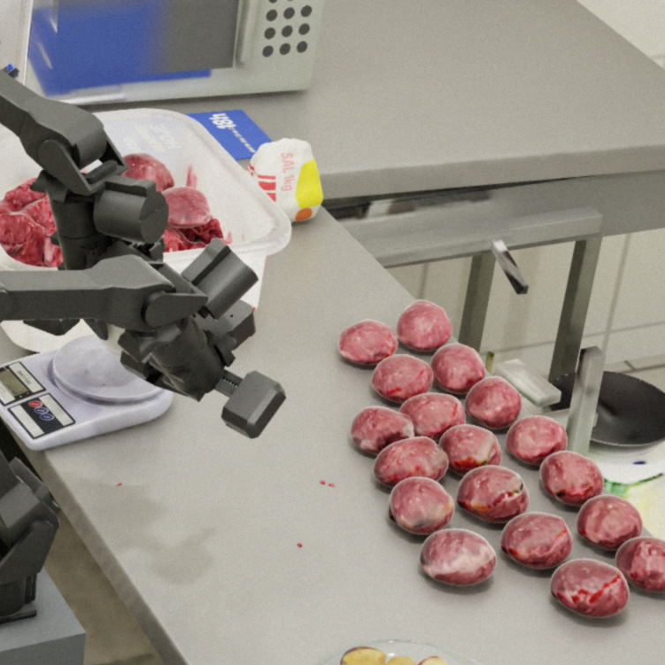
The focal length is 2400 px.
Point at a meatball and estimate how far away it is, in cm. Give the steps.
Location: (524, 546)
Opposite edges: (500, 540), (572, 540)
Size in the image = 572 - 500 = 72 px
True size ≈ 7.8 cm
Distance from the camera = focal length · true size / size in the image = 2400 · 7.8 / 72 = 260.0 cm
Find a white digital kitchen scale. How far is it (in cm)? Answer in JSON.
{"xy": [36, 387], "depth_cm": 278.0}
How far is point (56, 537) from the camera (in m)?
3.18
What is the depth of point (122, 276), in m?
2.34
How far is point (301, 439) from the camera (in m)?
2.78
